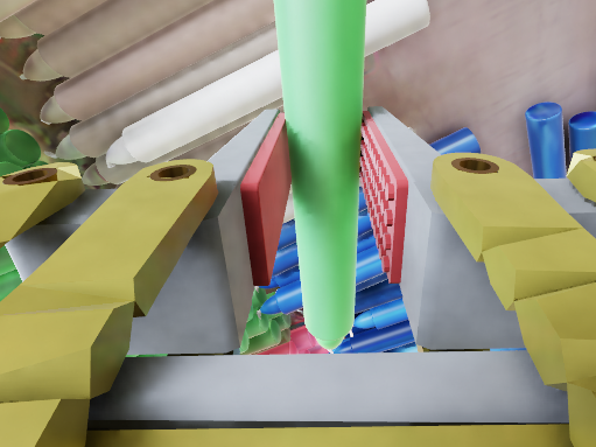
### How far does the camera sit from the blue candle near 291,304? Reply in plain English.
The range from the camera to the blue candle near 291,304 is 0.303 m.

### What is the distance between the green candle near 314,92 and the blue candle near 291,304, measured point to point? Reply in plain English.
The distance from the green candle near 314,92 to the blue candle near 291,304 is 0.243 m.

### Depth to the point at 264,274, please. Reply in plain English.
The range from the camera to the point at 264,274 is 0.065 m.

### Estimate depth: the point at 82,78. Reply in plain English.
The distance between the camera and the point at 82,78 comes out to 0.192 m.

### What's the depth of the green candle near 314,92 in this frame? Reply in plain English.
The green candle near 314,92 lies at roughly 0.082 m from the camera.

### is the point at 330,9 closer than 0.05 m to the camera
no

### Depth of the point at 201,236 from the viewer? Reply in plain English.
From the viewpoint of this photo, the point at 201,236 is 0.046 m away.

